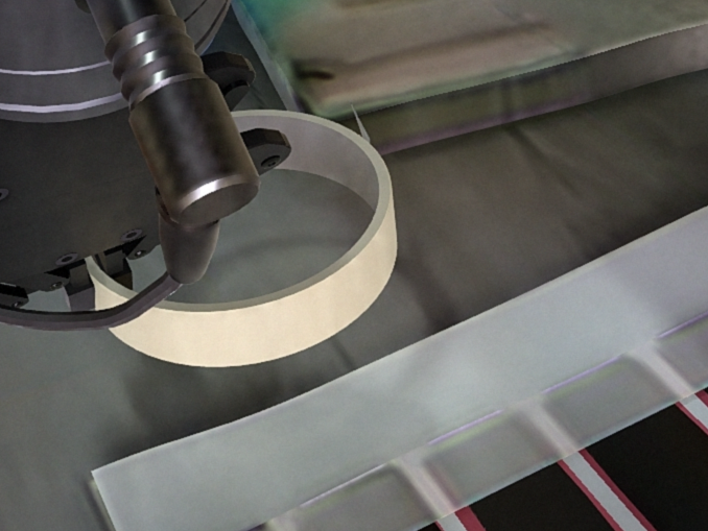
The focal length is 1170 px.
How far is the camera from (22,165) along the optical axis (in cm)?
20.5

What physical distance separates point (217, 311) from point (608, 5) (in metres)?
0.21

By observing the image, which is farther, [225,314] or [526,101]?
[526,101]

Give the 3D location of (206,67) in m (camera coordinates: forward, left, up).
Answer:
(0.249, 0.031, 0.042)

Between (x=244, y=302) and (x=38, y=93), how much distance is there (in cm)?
12.8

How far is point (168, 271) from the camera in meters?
0.16

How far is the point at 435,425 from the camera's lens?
0.30m

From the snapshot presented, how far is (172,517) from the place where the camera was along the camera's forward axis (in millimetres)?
282

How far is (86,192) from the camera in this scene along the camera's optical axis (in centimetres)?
22.8

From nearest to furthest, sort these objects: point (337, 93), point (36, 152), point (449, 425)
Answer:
point (36, 152), point (449, 425), point (337, 93)

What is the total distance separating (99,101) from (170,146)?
4.0cm

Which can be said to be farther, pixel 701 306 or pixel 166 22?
pixel 701 306

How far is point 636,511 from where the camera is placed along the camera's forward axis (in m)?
0.27

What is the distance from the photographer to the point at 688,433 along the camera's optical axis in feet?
0.94

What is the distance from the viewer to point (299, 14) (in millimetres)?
428

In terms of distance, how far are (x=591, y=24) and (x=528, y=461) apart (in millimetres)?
181

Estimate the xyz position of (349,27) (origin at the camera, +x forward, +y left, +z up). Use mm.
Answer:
(418, 2, 84)
